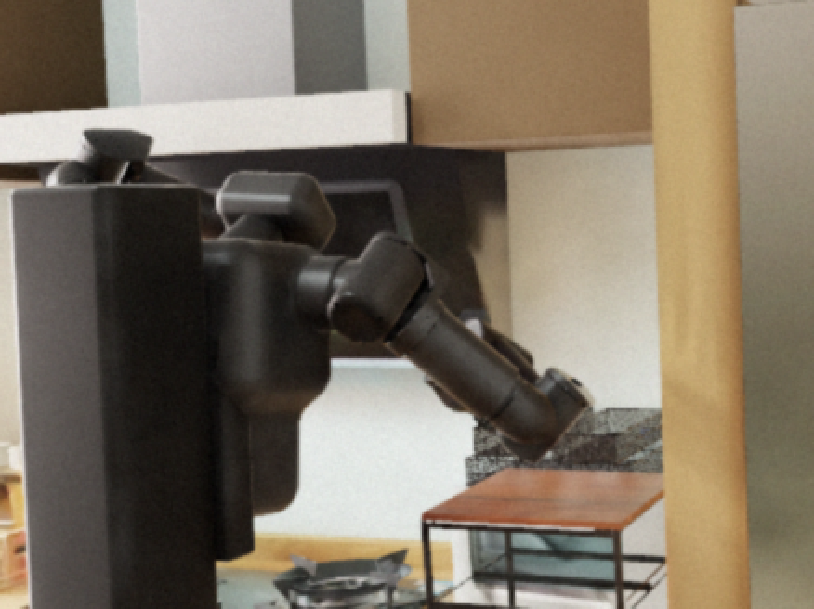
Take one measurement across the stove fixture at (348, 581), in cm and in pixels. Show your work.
True size ≈ 21.5 cm
Endpoints: (275, 586), (402, 578)
Size in pixels = sqrt((402 - 275)^2 + (586 - 578)^2) = 127 px
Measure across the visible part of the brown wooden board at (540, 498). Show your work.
True size ≈ 30.6 cm
Endpoints: (453, 495), (655, 503)
Size in pixels = sqrt((655 - 453)^2 + (503 - 495)^2) = 202 px
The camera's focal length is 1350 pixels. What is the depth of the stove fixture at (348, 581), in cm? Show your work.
Depth = focal length * true size / size in pixels = 1350 * 21.5 / 127 = 228.5 cm
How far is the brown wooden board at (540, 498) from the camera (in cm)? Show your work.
Depth = focal length * true size / size in pixels = 1350 * 30.6 / 202 = 204.5 cm
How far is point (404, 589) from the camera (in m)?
2.458
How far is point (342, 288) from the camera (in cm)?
173.0
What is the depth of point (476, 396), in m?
1.788
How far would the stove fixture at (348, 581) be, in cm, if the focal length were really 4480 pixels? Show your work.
Depth = focal length * true size / size in pixels = 4480 * 21.5 / 127 = 758.4 cm
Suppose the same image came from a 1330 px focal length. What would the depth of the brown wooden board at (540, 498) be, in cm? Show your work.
Depth = focal length * true size / size in pixels = 1330 * 30.6 / 202 = 201.5 cm
